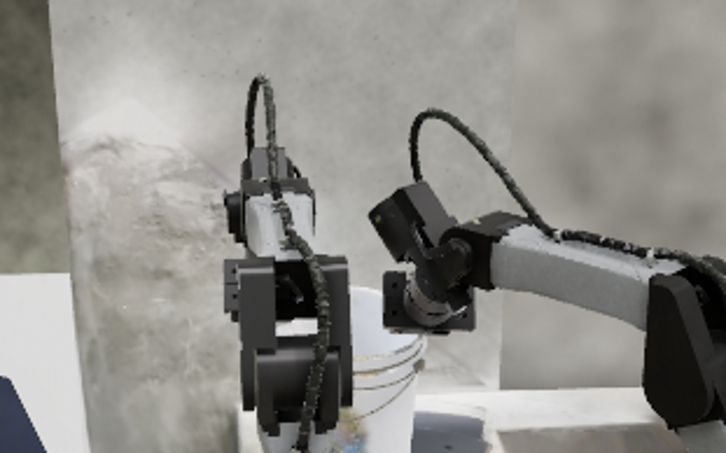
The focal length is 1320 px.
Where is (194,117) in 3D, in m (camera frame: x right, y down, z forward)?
(-0.216, -0.140, 1.694)

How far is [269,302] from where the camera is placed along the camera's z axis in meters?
1.06

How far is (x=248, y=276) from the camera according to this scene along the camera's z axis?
1.06m

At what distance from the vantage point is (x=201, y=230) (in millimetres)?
1745

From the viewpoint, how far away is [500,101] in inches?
68.58

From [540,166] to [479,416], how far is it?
1.146ft

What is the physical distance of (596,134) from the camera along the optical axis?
1.77 metres

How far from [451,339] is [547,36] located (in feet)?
1.43

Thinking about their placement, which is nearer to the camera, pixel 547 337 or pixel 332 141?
pixel 332 141

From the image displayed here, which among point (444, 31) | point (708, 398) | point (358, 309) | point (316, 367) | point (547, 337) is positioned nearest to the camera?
point (316, 367)

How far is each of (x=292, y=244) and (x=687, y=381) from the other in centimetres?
35.3

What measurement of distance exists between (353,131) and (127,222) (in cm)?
32.1

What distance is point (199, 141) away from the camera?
1705mm

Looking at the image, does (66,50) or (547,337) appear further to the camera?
(547,337)

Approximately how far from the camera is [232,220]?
4.212 ft

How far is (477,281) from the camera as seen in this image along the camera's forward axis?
1283mm

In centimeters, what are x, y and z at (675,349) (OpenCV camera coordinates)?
(26.4, 10.4, 113.0)
